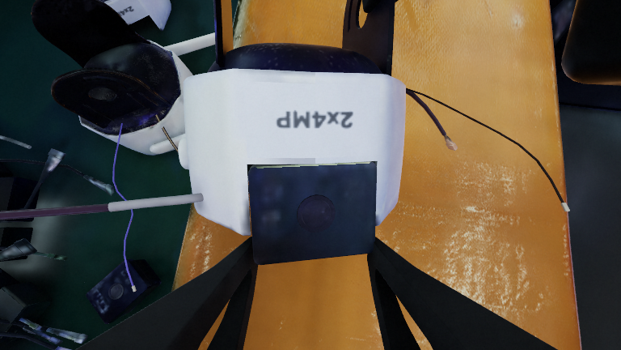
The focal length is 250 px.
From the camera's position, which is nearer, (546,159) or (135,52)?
(135,52)

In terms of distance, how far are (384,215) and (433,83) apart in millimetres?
300

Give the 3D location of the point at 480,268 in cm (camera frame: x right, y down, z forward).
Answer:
(19.9, 10.9, 29.2)

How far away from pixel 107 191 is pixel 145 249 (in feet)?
0.297

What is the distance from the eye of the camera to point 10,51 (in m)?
0.364

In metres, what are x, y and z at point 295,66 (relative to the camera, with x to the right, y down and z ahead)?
(-0.006, -0.043, 0.099)

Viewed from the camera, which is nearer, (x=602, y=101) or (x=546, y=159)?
(x=546, y=159)

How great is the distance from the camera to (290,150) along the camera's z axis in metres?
0.096

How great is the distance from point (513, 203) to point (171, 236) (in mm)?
421

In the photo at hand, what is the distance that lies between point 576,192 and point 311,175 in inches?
56.86

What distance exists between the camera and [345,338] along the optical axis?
0.907 feet

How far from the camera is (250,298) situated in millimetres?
106

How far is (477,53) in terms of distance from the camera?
1.161 ft

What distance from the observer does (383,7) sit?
12.3cm

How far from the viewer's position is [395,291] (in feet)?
0.278

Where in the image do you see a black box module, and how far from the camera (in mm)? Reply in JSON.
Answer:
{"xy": [342, 211], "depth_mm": 105}

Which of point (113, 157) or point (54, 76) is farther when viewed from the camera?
point (54, 76)

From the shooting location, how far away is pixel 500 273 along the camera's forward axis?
0.954 feet
